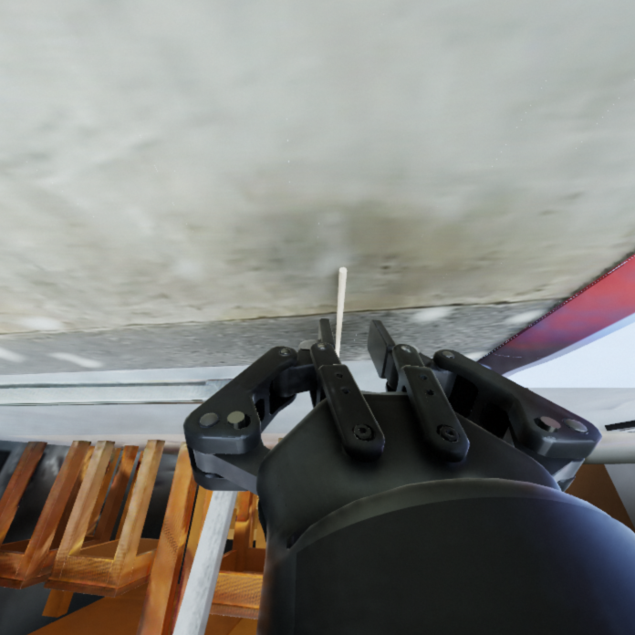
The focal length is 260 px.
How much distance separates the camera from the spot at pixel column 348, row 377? 97 mm.
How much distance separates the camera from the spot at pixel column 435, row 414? 81 mm.
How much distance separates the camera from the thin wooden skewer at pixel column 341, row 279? 145 mm.
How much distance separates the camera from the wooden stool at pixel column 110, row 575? 787 mm.
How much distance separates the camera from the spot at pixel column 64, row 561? 834 mm.
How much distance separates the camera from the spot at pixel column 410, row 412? 90 mm.
